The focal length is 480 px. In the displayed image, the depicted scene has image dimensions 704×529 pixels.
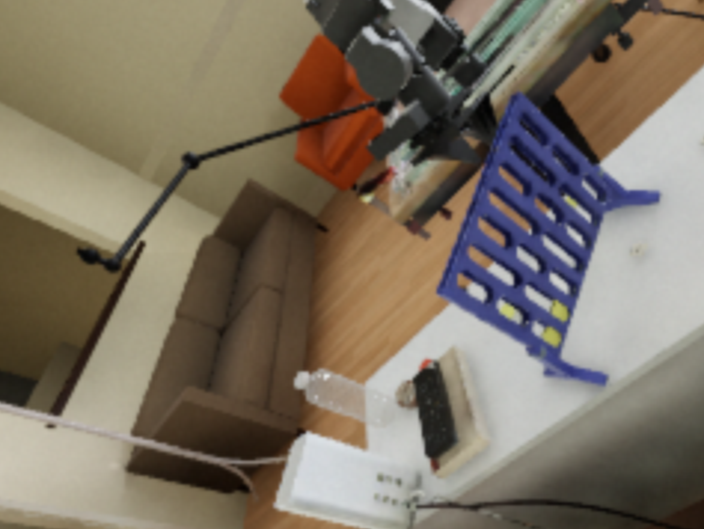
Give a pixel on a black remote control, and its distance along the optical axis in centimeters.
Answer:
[441, 423], 68.7 centimeters

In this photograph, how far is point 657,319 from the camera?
51.4 centimetres

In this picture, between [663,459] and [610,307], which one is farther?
[663,459]

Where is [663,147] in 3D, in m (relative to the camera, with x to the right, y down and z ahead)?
(0.453, -0.166, 0.639)

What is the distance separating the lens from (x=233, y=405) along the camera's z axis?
2364 mm

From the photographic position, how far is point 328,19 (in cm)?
64.5

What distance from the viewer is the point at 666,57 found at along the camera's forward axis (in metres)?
1.608

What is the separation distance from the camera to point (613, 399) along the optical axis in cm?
55.5

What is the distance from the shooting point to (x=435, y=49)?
907 mm

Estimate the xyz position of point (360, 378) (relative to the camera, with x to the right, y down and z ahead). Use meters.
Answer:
(0.091, 0.588, 2.398)

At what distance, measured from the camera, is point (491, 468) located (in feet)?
2.072

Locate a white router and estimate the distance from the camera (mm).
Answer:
[328,474], 665 mm

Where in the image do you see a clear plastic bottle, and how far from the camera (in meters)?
(349, 393), 0.852 meters

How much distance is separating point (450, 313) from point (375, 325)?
1653mm

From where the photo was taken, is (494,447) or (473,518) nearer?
(494,447)

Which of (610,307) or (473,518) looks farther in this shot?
(473,518)

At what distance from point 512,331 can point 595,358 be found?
5.57 inches

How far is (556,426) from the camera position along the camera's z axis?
574 millimetres

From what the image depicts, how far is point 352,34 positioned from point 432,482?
637 millimetres

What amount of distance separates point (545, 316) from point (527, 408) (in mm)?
157
